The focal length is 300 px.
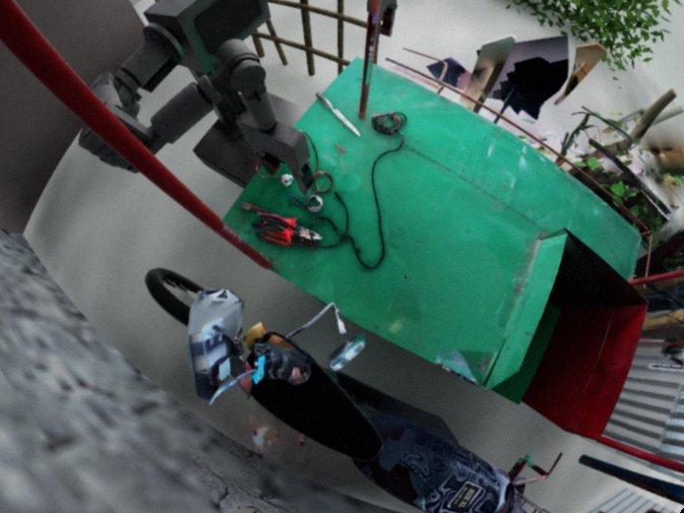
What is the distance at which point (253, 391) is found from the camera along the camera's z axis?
0.86m

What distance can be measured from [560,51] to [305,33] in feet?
4.93

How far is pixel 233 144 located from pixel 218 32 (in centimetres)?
80.1

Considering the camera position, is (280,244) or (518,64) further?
(518,64)

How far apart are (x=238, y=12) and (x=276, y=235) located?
2.365ft

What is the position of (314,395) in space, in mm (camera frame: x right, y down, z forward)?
(-84, 429, 848)

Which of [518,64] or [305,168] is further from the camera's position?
[518,64]

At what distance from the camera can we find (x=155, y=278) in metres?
1.17

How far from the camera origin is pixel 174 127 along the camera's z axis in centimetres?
44.5

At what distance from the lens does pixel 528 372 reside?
123.6 cm

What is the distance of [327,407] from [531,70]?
162.4 cm

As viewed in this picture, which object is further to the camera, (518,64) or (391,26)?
(518,64)

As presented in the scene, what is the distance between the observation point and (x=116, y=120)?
216mm

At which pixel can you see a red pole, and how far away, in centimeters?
[117,133], 22.3 centimeters

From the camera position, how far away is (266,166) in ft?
2.74

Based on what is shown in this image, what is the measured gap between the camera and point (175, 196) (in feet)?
1.21

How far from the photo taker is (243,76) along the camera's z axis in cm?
42.5

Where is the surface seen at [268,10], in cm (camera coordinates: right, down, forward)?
(-24.3, -81.6, 72.5)
